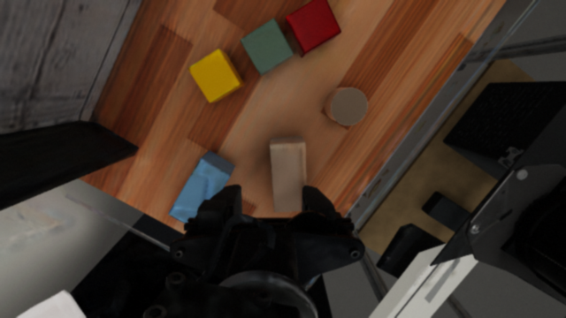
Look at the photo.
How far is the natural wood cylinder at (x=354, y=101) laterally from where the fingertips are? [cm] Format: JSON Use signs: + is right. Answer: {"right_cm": 6}
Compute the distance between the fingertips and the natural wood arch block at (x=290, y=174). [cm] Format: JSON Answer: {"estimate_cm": 3}
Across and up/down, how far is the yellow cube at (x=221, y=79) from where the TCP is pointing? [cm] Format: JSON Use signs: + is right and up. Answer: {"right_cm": -4, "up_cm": 9}
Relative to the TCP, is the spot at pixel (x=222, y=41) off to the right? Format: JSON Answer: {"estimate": false}
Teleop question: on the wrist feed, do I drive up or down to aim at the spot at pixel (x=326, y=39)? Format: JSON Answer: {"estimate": "up"}
